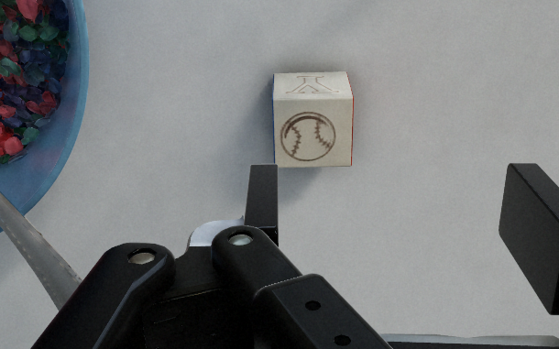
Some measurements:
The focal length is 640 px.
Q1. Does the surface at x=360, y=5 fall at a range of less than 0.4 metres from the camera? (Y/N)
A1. Y

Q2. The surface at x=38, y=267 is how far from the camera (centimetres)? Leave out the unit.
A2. 20.0

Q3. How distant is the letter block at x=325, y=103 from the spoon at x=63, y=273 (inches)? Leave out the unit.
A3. 4.3

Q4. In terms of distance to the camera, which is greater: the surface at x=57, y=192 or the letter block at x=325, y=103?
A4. surface at x=57, y=192

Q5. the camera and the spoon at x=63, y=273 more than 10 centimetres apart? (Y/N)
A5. Y

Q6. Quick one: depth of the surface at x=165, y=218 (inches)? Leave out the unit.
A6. 11.8

